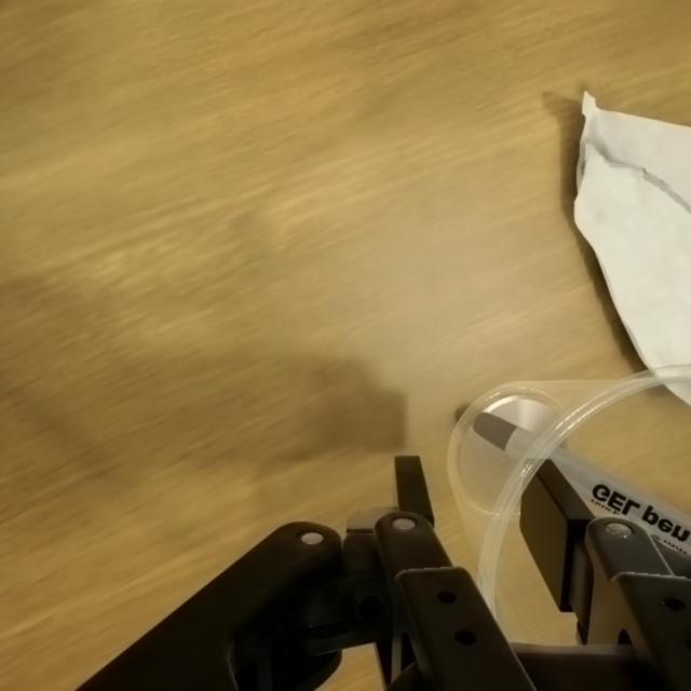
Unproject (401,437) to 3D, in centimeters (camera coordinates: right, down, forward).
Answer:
(1.9, 3.2, 21.1)

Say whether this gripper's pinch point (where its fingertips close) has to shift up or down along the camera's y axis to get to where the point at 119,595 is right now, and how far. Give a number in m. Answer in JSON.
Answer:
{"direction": "down", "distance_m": 0.043}

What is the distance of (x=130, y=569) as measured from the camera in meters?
0.198

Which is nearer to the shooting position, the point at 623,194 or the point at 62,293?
the point at 62,293

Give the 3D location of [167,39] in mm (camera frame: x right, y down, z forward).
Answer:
(-50, -87, 171)

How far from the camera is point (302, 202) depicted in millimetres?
188

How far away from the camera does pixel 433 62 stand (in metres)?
0.189

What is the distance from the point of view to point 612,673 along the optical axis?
8.5cm

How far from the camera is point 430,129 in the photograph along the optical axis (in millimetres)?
193

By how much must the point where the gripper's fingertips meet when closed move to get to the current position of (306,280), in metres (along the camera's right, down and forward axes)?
(-0.047, -0.060, 0.027)

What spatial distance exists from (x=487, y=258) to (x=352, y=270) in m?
0.047

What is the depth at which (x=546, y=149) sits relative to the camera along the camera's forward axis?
0.203 meters

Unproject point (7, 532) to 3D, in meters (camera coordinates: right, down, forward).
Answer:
(-0.105, 0.058, 0.187)

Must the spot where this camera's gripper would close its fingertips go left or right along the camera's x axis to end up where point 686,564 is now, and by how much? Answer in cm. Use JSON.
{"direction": "right", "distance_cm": 3.2}

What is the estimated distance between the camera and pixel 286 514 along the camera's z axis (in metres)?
0.207

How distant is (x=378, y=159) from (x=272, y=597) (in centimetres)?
13.8

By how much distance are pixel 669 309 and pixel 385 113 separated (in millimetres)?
124

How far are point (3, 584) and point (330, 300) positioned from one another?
136 mm

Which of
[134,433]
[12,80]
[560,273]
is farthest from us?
[560,273]

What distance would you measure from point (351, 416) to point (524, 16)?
141 millimetres

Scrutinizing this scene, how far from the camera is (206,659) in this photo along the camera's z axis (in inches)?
3.25

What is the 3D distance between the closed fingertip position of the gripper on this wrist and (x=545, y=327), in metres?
0.077

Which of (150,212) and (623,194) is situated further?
(623,194)

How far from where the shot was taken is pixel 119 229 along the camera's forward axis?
0.582 ft

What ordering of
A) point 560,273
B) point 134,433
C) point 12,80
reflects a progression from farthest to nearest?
point 560,273
point 134,433
point 12,80

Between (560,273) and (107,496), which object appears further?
(560,273)

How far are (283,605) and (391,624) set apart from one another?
0.089ft
